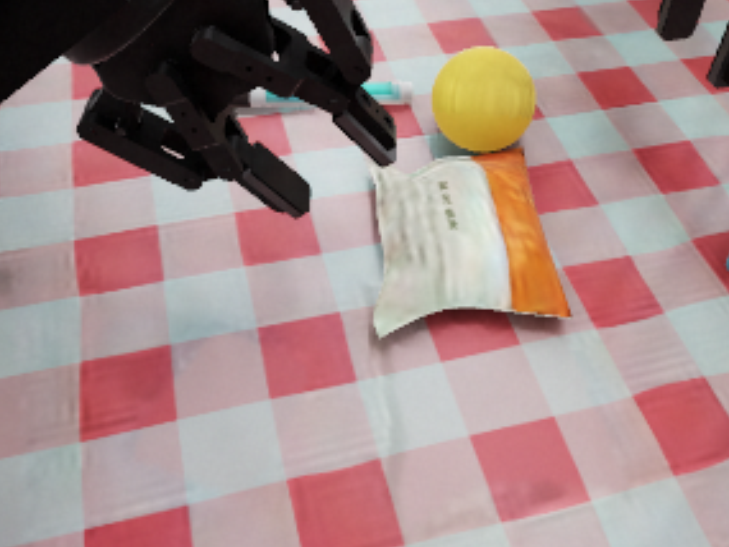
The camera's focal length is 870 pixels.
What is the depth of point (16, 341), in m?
0.406
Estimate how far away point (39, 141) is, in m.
0.509
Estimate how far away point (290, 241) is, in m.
0.464
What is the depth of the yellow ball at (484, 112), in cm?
50.2
